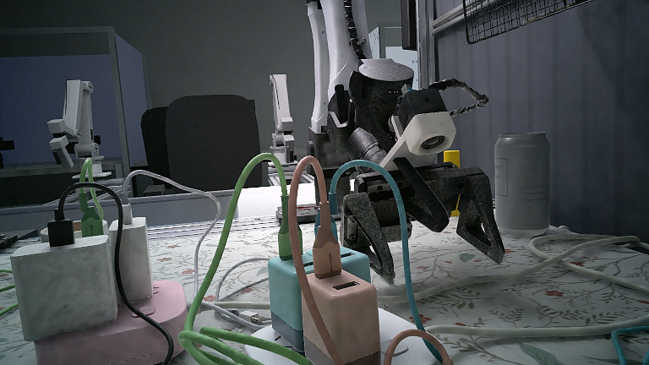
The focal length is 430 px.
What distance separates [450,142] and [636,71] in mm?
325

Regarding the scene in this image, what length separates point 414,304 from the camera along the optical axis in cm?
23.6

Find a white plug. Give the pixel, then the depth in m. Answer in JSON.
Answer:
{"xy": [67, 302], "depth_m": 0.281}

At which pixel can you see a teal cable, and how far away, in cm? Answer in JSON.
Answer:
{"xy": [403, 226], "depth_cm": 24.5}

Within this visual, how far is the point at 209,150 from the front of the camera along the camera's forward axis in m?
2.197

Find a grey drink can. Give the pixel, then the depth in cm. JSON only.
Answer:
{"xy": [518, 161], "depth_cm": 54.3}

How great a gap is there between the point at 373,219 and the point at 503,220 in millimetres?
279

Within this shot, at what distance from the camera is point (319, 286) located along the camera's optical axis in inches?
8.43

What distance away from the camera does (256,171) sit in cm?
225.9

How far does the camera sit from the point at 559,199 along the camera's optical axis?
661 mm

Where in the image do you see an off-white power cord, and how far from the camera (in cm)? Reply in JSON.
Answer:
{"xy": [617, 325], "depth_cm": 30.2}

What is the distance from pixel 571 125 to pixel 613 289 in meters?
0.317

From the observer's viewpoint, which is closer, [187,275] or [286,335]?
[286,335]

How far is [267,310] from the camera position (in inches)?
14.98

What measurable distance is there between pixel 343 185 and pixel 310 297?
56.6 cm

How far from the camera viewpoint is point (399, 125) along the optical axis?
1.240 ft

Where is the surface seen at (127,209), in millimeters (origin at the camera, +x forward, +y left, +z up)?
(336, 153, -21)

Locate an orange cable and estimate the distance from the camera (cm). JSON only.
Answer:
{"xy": [315, 315], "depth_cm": 16.4}

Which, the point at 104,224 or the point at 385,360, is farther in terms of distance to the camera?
the point at 104,224

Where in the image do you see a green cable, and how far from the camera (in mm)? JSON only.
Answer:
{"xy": [188, 337], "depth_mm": 169}

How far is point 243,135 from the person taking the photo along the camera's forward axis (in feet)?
7.384

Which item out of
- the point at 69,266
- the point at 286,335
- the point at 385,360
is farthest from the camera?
the point at 69,266

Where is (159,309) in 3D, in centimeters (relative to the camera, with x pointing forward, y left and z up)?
(31.6, 12.0, -9.3)
